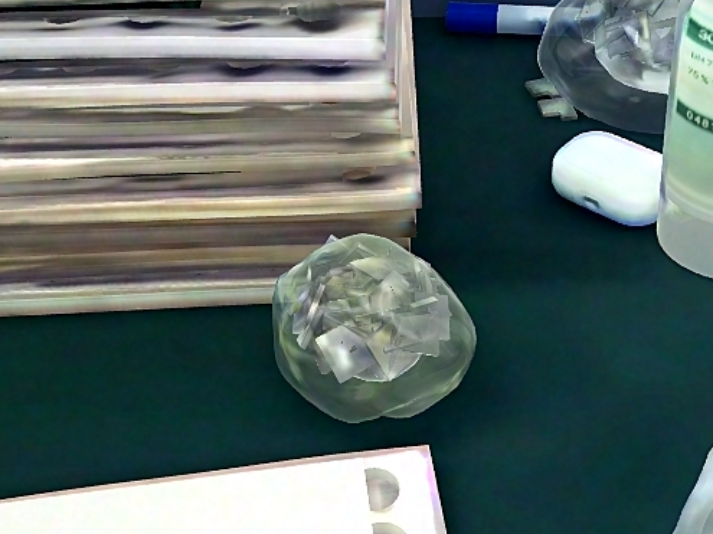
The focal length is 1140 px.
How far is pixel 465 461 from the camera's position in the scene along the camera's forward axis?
0.479 metres

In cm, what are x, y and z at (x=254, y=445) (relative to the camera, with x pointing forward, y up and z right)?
(49.5, -7.7, -4.4)

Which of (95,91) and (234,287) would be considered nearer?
(95,91)

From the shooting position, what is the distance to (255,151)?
518mm

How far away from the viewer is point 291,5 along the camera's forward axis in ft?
1.636

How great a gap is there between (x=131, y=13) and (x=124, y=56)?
21 mm

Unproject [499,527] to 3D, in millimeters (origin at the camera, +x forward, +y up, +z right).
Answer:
(452, -104, 57)

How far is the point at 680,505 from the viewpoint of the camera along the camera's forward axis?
45.4 cm

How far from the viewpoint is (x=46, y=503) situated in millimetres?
461

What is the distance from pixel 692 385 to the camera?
1.651 feet

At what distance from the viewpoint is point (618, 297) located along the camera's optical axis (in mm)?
550

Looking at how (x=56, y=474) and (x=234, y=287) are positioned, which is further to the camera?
(x=234, y=287)

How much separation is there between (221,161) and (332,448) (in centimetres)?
13.7

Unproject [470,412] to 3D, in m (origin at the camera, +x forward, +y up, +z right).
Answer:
(0.500, -0.064, 0.050)

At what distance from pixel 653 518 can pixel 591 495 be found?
2.6 cm

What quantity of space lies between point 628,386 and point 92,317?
0.849 ft

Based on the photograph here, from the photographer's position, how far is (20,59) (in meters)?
0.512

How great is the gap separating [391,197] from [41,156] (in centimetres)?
15.9

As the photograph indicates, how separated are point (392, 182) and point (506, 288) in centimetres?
8.2

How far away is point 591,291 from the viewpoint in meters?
0.555
